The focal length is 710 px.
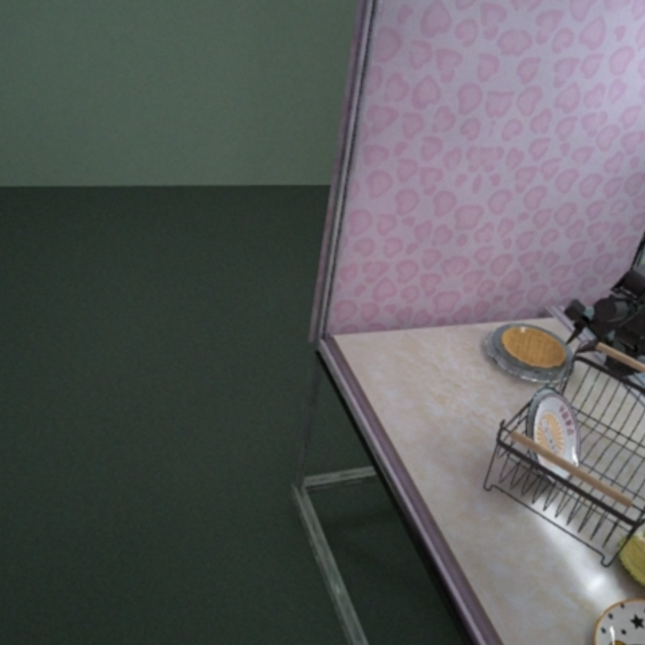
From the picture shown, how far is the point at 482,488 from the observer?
1483mm

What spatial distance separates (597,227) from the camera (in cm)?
203.5

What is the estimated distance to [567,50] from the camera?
1.683 metres

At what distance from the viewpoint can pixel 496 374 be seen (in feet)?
5.992

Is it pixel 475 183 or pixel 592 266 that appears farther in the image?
pixel 592 266

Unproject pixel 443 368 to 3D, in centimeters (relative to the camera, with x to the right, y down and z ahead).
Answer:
(31.4, 11.9, 181.9)

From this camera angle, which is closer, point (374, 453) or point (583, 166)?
point (374, 453)

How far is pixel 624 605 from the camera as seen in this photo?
49.11 inches

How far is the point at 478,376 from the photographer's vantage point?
1.811m

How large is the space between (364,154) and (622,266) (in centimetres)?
99.3

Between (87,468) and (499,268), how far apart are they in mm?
1484

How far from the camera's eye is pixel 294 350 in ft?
10.038

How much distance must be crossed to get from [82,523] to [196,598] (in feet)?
1.468

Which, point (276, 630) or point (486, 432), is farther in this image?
point (276, 630)

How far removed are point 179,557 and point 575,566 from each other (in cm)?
124.3

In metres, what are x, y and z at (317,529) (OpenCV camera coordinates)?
(-0.015, 0.617, 2.088)

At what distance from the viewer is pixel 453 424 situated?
5.390 feet
